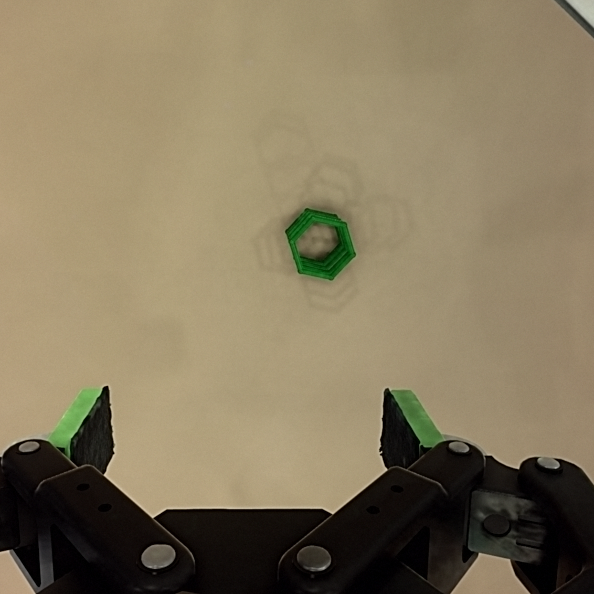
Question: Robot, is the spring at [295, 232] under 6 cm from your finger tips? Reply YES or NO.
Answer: NO.

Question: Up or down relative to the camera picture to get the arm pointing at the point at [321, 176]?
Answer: Up.

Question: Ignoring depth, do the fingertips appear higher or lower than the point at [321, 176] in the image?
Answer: Lower.

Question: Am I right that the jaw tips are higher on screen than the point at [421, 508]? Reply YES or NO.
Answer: YES.

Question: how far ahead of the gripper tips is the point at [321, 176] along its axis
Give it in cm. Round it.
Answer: 16 cm.

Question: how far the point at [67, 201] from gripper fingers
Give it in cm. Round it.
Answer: 20 cm.

